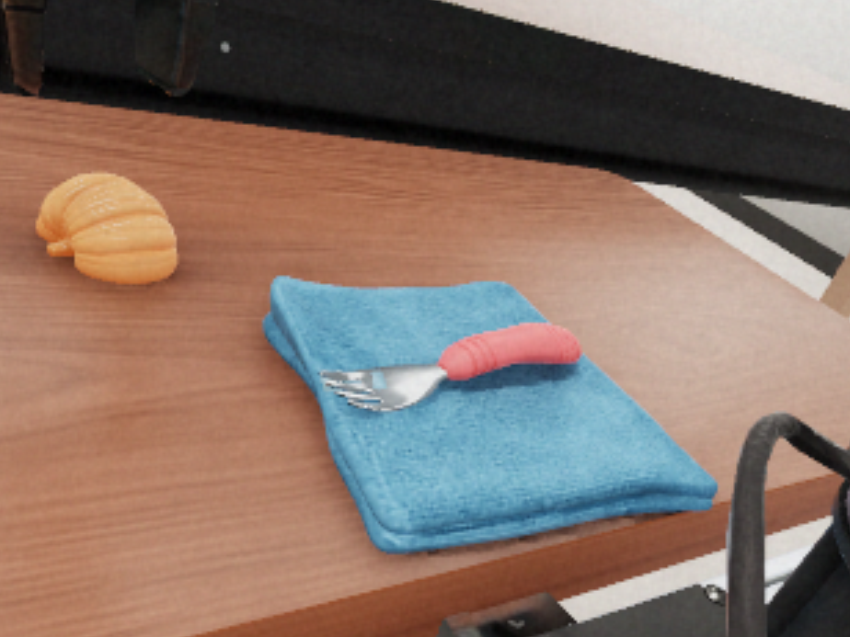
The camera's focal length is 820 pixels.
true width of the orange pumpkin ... 56 mm
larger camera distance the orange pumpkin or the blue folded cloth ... The orange pumpkin
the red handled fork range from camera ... 313 mm
